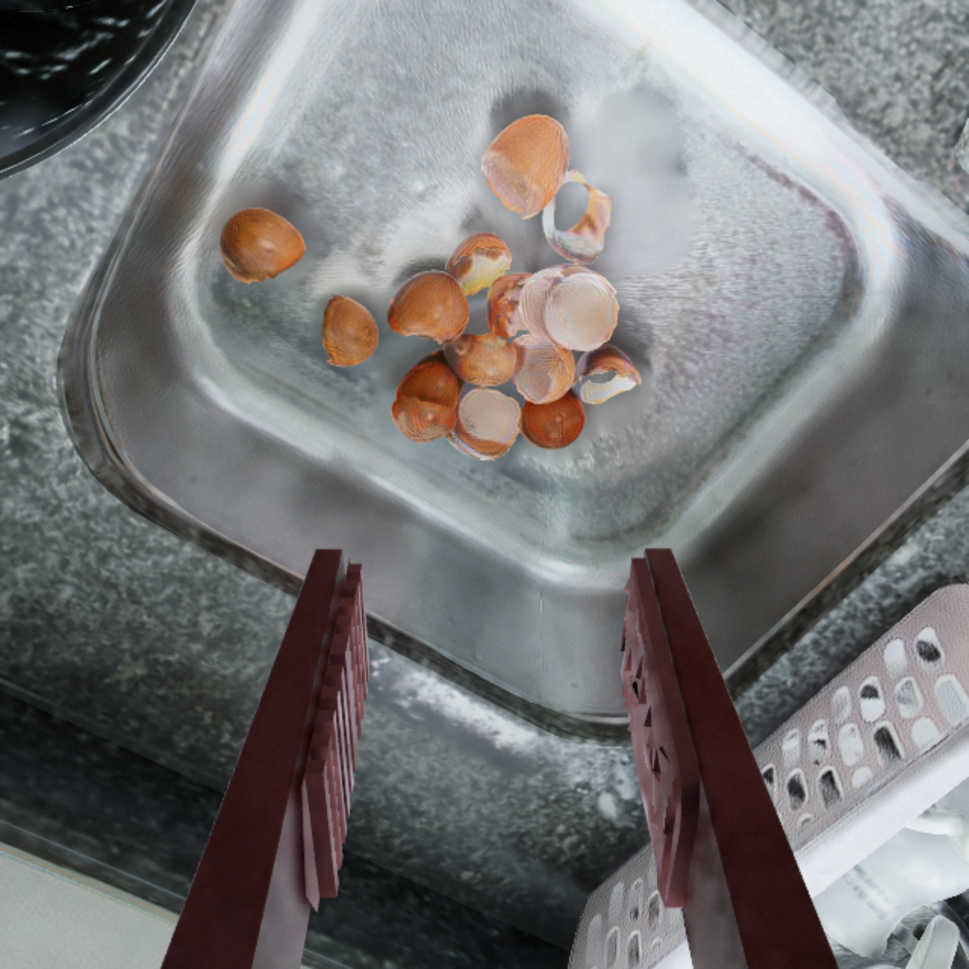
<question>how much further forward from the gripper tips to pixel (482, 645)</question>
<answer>34.2 cm</answer>
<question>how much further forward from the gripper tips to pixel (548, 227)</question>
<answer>43.5 cm</answer>
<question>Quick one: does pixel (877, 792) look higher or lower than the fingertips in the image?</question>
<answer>lower</answer>
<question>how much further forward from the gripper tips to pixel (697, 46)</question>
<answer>37.4 cm</answer>
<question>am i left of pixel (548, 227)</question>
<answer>yep</answer>
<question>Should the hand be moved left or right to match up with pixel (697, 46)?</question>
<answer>right</answer>
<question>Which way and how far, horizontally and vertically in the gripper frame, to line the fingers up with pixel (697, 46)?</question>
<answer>9.4 cm to the right, 3.6 cm up</answer>
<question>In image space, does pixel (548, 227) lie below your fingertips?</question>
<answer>nope</answer>
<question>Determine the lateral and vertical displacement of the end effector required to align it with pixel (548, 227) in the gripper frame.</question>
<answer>3.4 cm to the right, 6.4 cm down</answer>
